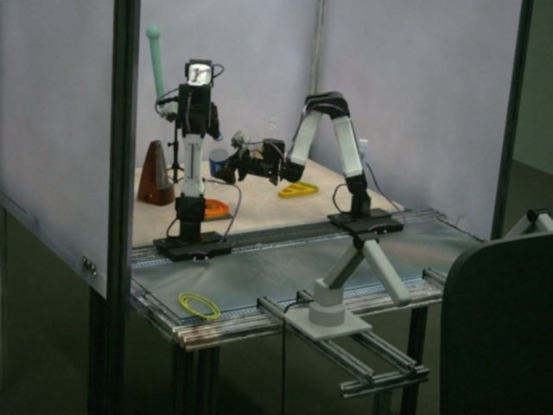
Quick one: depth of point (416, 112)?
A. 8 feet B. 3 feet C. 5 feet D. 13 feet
D
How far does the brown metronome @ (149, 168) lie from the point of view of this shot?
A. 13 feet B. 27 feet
A
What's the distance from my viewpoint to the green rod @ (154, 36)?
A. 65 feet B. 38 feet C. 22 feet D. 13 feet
D
